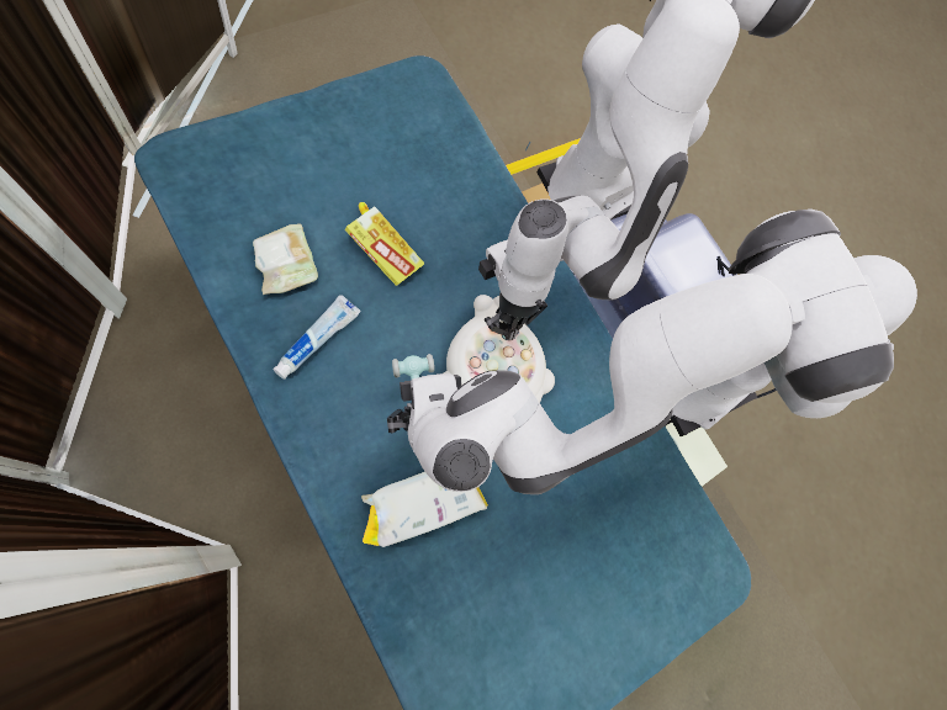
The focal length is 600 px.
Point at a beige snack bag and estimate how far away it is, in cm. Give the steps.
Location: (285, 257)
Opposite edges: (257, 268), (310, 250)
Size in pixels = sqrt((310 - 257)^2 + (268 - 250)^2) = 56 px
Physical size ≈ 10.6 cm
Distance from the camera = focal length * physical size / size in pixels = 600 * 10.6 / 56 = 113.6 cm
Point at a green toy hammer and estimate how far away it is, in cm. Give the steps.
Location: (408, 367)
Opposite edges: (393, 370), (433, 365)
Size in pixels = sqrt((433 - 393)^2 + (370 - 365)^2) = 40 px
Physical size ≈ 7.2 cm
Distance from the camera = focal length * physical size / size in pixels = 600 * 7.2 / 40 = 108.0 cm
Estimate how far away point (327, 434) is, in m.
1.12
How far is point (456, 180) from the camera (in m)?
1.33
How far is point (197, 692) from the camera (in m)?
1.20
